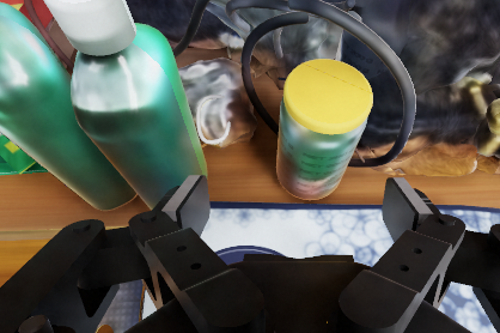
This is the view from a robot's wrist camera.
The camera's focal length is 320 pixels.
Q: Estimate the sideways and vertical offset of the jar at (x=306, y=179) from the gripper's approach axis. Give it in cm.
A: right by 1.0, down by 4.2
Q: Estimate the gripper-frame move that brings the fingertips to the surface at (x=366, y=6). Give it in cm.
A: right by 5.8, up by 9.1, forward by 16.2
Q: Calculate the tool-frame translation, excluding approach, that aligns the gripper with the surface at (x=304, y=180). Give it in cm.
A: right by 0.8, down by 4.4
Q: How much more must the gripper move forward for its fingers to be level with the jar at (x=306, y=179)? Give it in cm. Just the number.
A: 11.7
